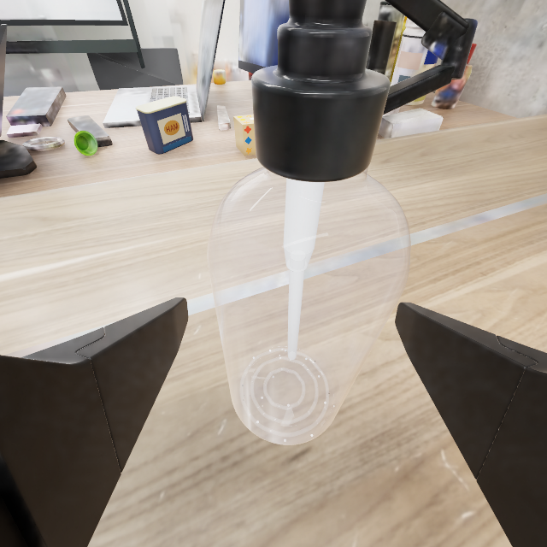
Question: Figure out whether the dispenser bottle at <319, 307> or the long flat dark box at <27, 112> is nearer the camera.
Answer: The dispenser bottle is closer to the camera.

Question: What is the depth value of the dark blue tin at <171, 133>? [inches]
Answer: Approximately 21.3 in.

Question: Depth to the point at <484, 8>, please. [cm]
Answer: It's 76.1 cm away.

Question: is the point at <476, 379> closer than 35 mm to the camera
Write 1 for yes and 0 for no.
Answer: 0

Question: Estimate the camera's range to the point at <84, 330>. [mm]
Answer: About 213 mm from the camera.

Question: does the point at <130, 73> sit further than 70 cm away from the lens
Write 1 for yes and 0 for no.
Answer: 1

